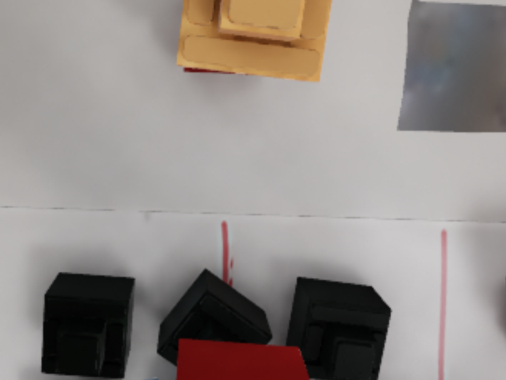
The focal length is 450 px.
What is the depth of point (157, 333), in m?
0.192
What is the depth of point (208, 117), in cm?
18.1
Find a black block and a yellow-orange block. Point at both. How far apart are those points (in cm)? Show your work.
Black block: at (79, 346), depth: about 15.9 cm
Yellow-orange block: at (283, 19), depth: about 8.6 cm
Gap across the image: about 11.4 cm
Depth gap = 15.9 - 8.6 = 7.3 cm
Total distance = sqrt(gap across the image^2 + depth gap^2) = sqrt(11.4^2 + 7.3^2) = 13.5 cm
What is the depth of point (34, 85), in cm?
17.9
